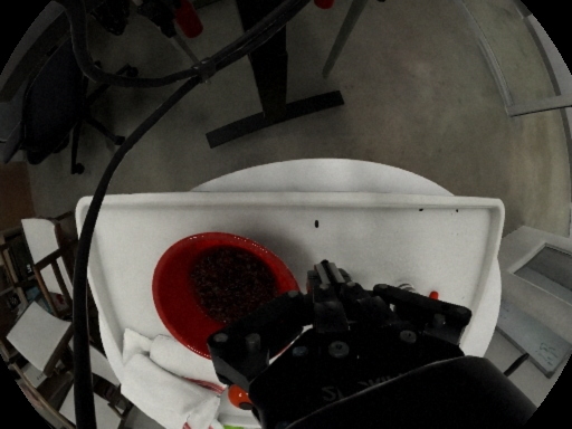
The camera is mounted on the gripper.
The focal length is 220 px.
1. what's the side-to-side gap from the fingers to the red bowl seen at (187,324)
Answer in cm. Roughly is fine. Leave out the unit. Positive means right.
-15
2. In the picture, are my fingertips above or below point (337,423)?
above
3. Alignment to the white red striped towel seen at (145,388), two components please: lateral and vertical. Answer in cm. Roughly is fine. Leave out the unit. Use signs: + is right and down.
[-27, 27]
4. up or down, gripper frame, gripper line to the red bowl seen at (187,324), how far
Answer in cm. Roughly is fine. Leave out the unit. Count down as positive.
9
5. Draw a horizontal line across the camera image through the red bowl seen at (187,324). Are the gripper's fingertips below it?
no
